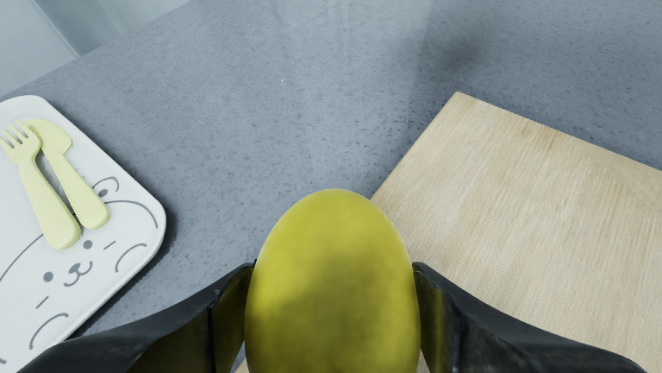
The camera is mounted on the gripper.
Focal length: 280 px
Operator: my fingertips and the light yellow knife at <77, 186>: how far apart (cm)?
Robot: 23.1
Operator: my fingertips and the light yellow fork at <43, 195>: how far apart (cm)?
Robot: 24.3
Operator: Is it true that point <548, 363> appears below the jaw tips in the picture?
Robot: yes
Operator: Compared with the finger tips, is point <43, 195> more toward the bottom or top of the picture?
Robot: top
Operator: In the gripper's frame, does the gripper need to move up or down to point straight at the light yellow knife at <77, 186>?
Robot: up
